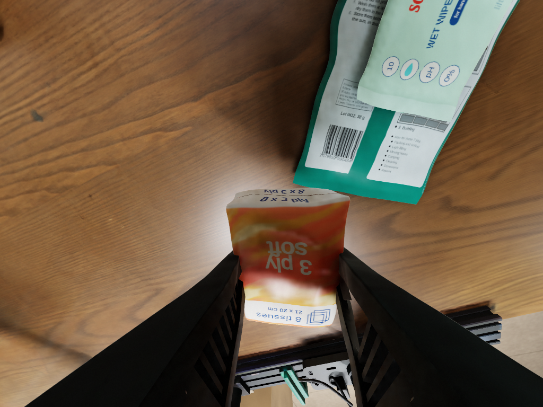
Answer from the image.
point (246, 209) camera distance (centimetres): 6.8
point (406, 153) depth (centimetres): 16.7
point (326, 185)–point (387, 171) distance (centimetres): 6.3
